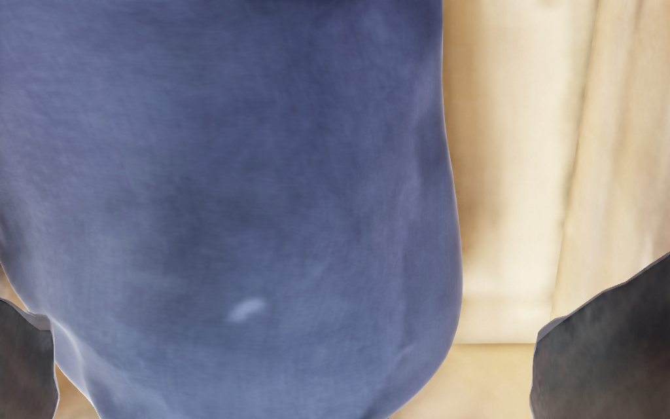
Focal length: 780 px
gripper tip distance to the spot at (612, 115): 7.0cm
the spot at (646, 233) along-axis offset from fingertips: 2.5cm
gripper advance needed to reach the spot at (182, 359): 2.1cm
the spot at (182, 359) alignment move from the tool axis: 1.8cm left; 2.2cm down
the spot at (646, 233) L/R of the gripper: right
